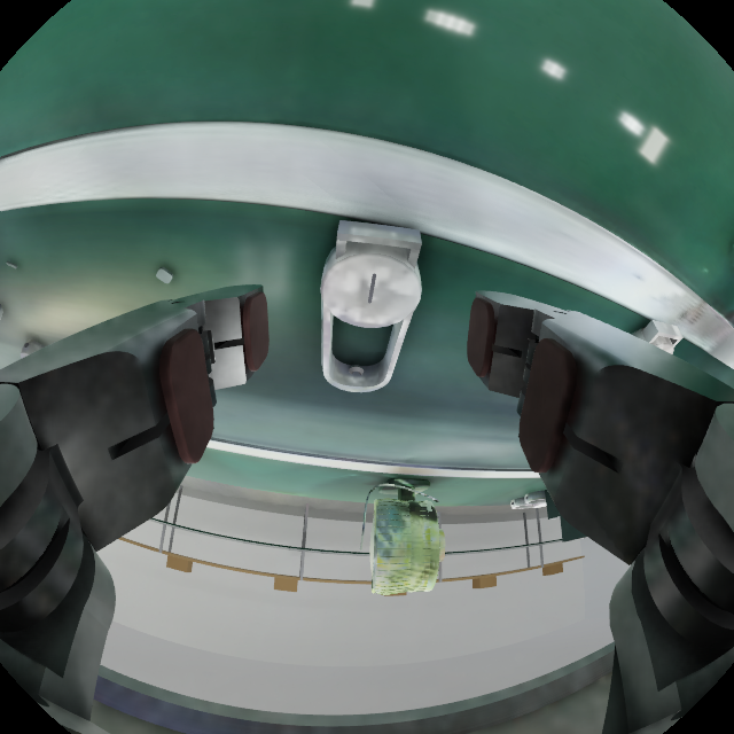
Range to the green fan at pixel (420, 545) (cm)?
approximately 46.1 centimeters
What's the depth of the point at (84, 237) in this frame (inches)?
approximately 6.6 inches
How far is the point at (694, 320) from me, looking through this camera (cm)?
approximately 20.5 centimeters
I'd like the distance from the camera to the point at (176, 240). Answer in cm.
approximately 18.1 centimeters
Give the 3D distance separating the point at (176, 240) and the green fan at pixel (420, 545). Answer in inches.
approximately 20.1 inches
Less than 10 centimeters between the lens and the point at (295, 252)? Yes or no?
no
